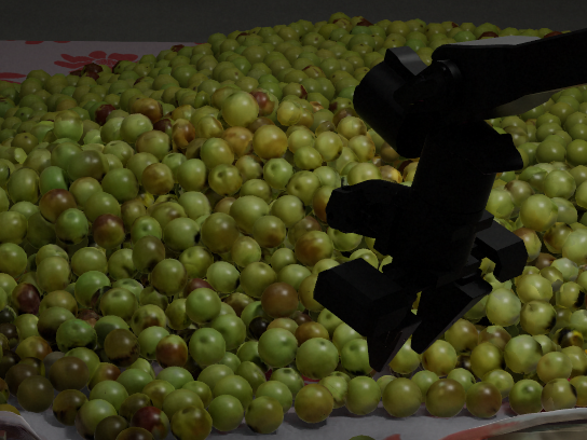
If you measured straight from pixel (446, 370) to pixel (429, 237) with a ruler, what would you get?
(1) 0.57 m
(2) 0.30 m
(2) 0.30 m
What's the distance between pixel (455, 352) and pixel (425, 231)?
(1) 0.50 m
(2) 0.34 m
(2) 0.34 m
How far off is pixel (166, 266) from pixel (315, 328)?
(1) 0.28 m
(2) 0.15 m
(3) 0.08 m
(2) 0.15 m
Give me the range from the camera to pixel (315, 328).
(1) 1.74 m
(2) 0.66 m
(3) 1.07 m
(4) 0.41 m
(1) 1.74 m
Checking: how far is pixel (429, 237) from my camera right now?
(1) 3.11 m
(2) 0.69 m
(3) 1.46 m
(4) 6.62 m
(3) 1.46 m
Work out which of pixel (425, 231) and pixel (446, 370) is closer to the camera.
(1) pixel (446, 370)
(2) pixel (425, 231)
(2) pixel (425, 231)
